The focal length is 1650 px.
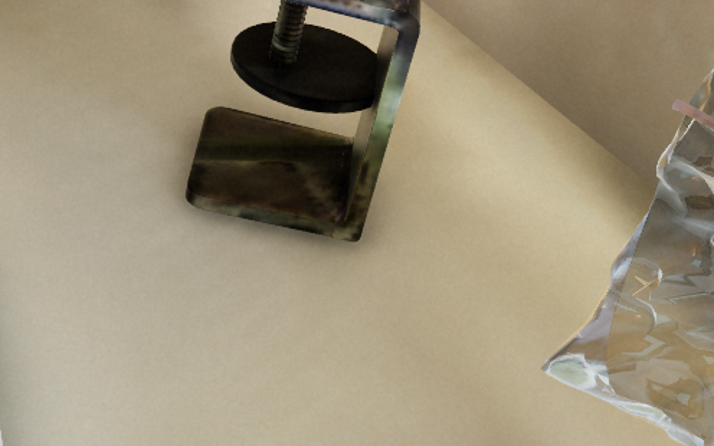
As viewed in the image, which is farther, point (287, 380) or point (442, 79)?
point (442, 79)

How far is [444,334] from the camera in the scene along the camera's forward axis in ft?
1.427

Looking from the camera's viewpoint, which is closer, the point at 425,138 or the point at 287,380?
the point at 287,380

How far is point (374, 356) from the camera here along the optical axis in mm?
421

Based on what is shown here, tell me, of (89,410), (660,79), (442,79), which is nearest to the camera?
(89,410)

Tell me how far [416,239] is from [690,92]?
0.102 meters

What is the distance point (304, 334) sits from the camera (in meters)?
0.422

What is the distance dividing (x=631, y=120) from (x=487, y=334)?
0.119 metres

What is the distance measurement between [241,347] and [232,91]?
0.126m

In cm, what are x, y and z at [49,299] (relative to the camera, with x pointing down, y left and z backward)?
(1.9, 7.6, -41.1)

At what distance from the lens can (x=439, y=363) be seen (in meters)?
0.424

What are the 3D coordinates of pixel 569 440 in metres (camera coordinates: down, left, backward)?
(0.054, -0.053, -0.410)

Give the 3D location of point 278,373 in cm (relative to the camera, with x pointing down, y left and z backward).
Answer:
(3.7, 1.9, -40.7)

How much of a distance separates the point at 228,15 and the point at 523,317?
0.553 feet

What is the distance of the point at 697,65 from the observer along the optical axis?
50.0cm

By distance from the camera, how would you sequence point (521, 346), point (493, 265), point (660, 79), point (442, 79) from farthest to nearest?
point (442, 79) > point (660, 79) > point (493, 265) > point (521, 346)

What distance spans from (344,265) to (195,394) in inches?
2.89

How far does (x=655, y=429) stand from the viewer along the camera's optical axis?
0.421 metres

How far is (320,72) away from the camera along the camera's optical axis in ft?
1.502

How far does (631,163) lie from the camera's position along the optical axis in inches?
20.84

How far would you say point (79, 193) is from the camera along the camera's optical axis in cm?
45.2

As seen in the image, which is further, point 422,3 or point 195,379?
point 422,3

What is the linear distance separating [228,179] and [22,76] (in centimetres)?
7.7
